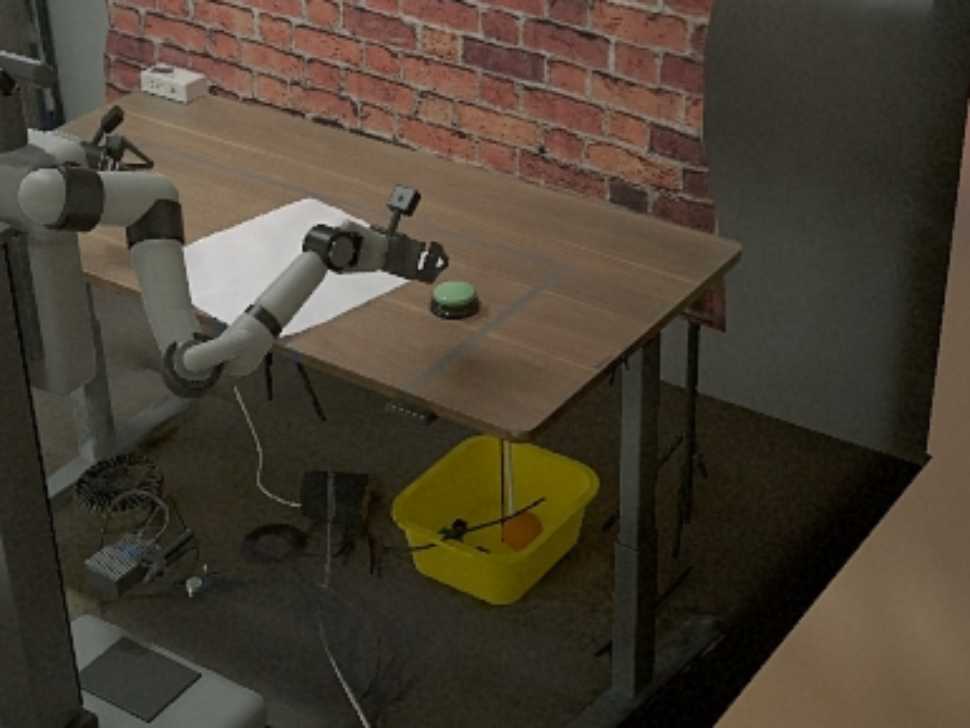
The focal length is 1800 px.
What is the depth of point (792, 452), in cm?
419.7
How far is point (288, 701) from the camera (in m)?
3.541
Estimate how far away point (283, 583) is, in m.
3.864
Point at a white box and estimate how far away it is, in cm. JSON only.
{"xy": [195, 84], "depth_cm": 396.2}
